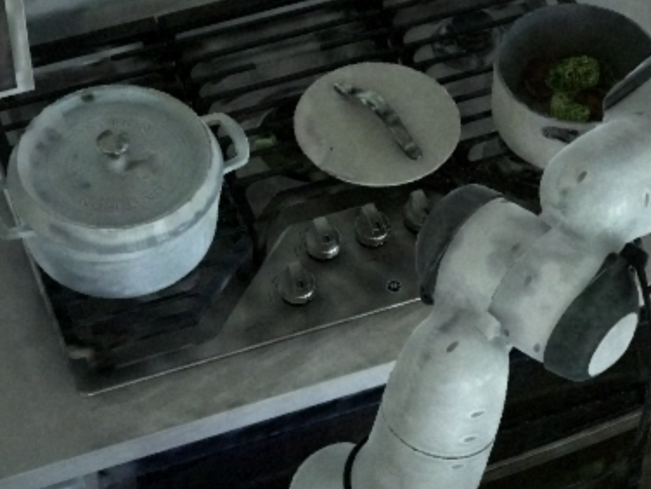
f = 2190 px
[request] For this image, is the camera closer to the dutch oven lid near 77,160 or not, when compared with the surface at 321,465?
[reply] no
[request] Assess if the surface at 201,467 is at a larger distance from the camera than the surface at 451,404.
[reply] yes
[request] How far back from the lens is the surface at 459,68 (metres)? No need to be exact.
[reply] 2.8
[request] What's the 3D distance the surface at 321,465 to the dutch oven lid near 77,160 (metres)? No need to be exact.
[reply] 0.5
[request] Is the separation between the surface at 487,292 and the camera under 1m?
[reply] no
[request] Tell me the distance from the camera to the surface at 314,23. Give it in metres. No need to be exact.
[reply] 2.9
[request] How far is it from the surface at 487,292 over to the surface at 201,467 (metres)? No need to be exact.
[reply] 0.7
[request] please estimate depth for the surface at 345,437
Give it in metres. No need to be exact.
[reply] 2.6
